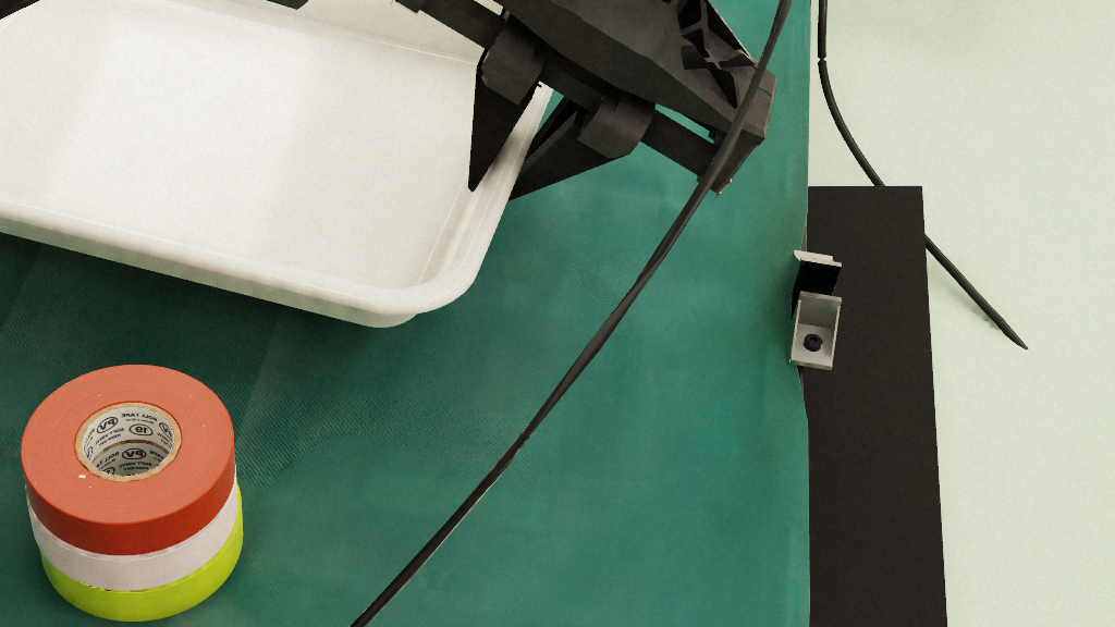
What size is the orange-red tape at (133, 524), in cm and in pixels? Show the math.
Real size ≈ 7.4 cm
Edge pixels: (25, 480), (233, 439)
Size in pixels = √((233 - 25)² + (480 - 439)²) = 212 px
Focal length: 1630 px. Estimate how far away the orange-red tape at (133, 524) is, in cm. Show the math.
Distance = focal length × real size / size in pixels = 1630 × 7.4 / 212 = 56.9 cm
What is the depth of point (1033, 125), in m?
1.035
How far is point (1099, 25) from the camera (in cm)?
112.4
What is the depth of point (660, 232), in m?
0.790
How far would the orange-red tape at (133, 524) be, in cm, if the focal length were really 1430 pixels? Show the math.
Distance = focal length × real size / size in pixels = 1430 × 7.4 / 212 = 49.9 cm
